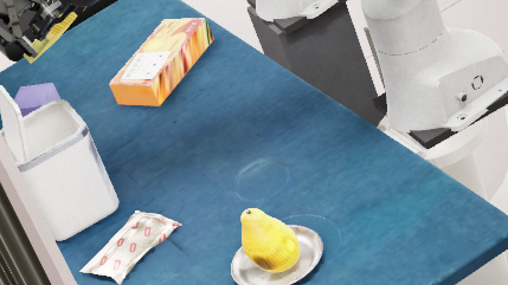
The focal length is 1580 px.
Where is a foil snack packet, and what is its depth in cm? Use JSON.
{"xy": [136, 232], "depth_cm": 251.2}
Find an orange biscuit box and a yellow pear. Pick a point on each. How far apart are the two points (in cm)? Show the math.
Orange biscuit box: at (154, 71), depth ≈ 281.7 cm
Yellow pear: at (262, 232), depth ≈ 228.7 cm
Difference in the image plane ≈ 30.9 cm
Depth difference = 281.7 - 228.7 = 53.0 cm
Distance = √(difference in the image plane² + depth difference²) = √(30.9² + 53.0²) = 61.3 cm
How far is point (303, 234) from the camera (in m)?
2.370
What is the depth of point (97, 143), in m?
2.793
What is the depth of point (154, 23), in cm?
305.6
